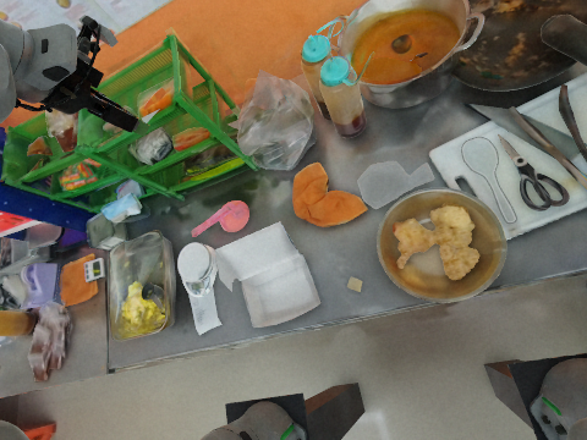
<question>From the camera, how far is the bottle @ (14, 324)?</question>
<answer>42.6 inches.</answer>
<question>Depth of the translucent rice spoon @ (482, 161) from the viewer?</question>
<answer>31.3 inches.</answer>
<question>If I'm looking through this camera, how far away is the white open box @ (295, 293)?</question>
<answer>33.8 inches.</answer>
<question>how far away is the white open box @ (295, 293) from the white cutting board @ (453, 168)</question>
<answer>18.4 inches.</answer>
